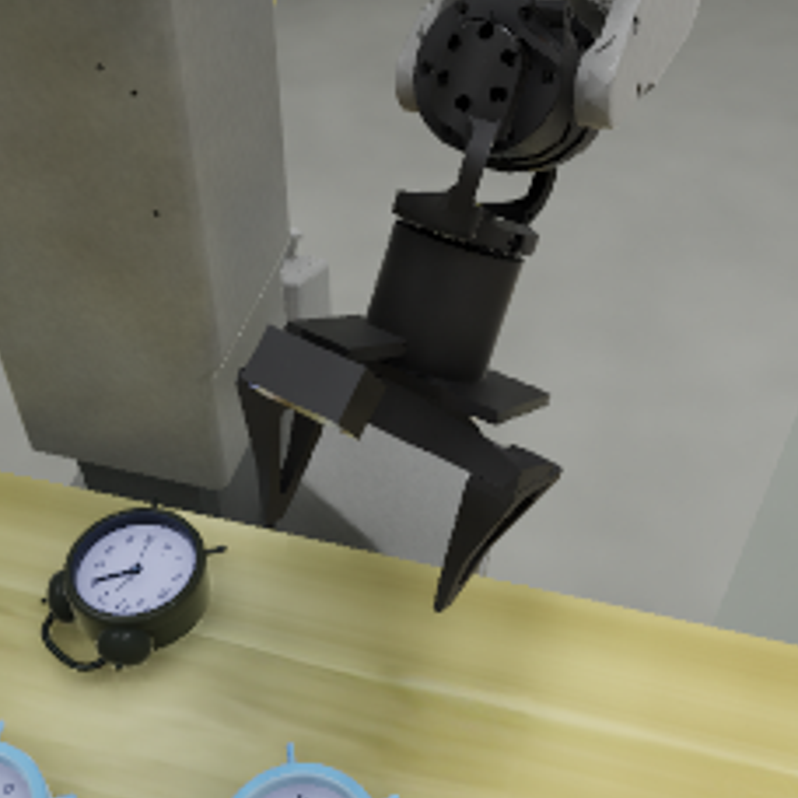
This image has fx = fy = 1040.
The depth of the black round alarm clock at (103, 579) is 63.0 cm.
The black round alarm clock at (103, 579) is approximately 8.9 cm in width.
